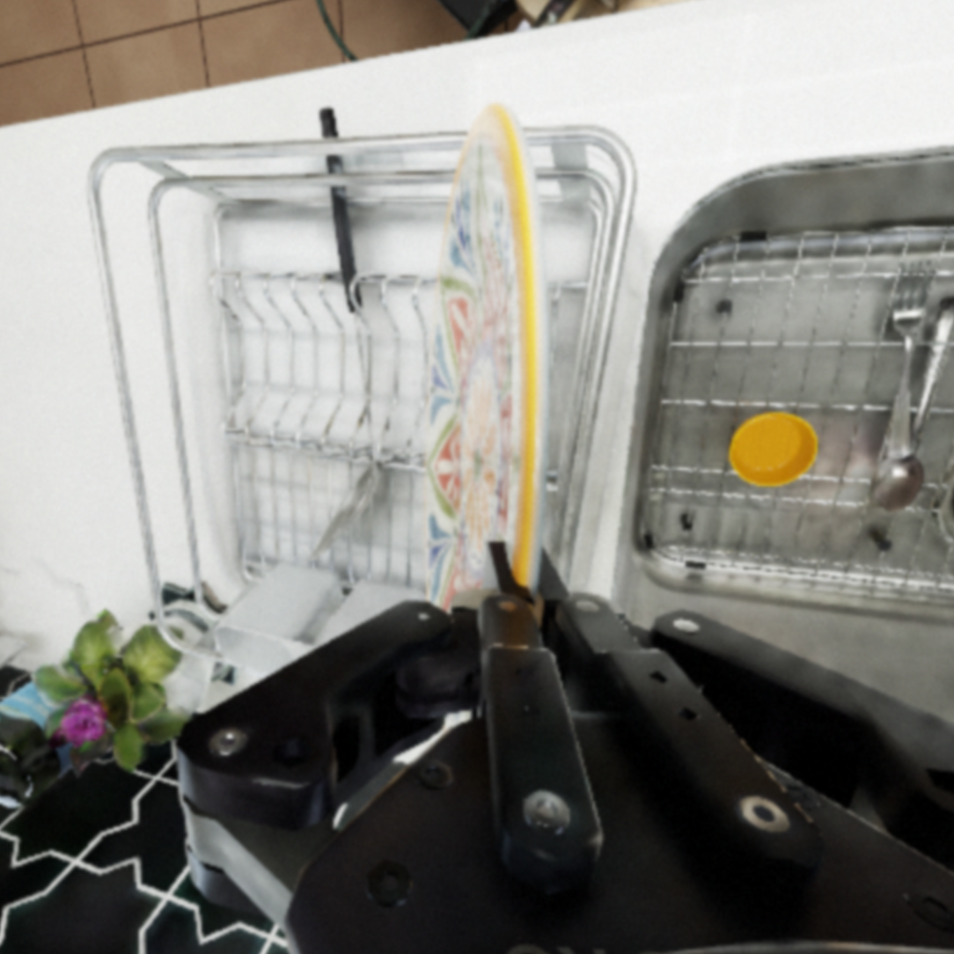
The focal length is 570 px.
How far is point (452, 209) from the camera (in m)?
0.27
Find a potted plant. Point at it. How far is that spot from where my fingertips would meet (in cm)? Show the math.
Where the fingertips would meet: at (514, 574), depth ~ 16.8 cm
Potted plant: at (135, 698), depth ~ 52.6 cm
Forward = object depth - fingertip depth = 52.6 - 16.8 = 35.8 cm
Right of the fingertips ~ -28.0 cm
Down from the fingertips ~ 14.7 cm
Total distance = sqrt(forward**2 + right**2 + down**2) = sqrt(35.8**2 + (-28.0)**2 + 14.7**2) = 47.8 cm
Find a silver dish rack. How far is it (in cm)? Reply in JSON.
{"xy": [153, 156], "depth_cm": 34.6}
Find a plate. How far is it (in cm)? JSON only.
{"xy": [471, 313], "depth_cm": 27.9}
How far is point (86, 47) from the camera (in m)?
1.39
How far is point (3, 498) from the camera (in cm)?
71.0
